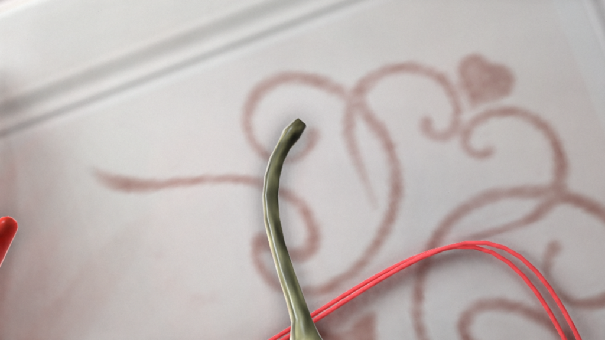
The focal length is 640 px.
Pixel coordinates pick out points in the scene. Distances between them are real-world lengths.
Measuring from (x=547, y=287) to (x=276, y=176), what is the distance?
0.06 metres

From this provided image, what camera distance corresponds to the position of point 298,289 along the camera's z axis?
0.10 metres

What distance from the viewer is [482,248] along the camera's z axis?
0.12 metres

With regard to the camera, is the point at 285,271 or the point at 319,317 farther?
the point at 319,317

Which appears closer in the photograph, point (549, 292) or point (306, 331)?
point (306, 331)

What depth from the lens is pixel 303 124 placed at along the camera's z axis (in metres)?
0.11

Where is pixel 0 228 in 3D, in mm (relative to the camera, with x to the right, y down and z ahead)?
(-47, 9, 101)

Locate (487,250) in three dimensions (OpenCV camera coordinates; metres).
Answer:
(0.036, 0.016, 0.125)

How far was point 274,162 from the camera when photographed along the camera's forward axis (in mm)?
110

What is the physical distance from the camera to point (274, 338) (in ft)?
0.42

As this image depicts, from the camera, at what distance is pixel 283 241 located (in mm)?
106

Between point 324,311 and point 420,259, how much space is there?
0.02 m

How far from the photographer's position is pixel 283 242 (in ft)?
0.35

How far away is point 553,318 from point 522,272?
0.034ft

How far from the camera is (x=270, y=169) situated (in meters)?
0.11
